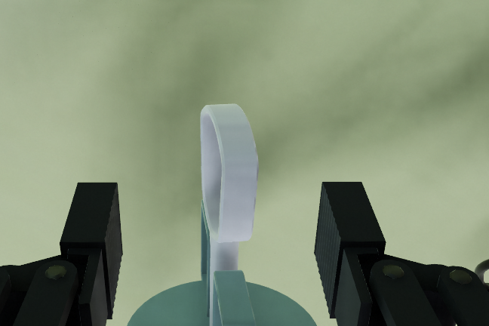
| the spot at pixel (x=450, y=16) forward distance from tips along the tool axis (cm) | 18.9 |
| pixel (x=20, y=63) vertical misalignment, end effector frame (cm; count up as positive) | -2.9 |
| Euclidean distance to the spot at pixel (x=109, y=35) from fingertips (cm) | 17.2 |
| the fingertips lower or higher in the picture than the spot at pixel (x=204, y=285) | higher |
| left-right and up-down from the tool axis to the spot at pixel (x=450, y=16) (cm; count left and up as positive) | [-11.3, -1.8] |
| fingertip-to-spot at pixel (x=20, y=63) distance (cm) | 18.2 |
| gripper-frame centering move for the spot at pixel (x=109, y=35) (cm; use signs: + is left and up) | [4.3, -1.8] |
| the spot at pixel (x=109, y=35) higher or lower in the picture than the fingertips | higher |
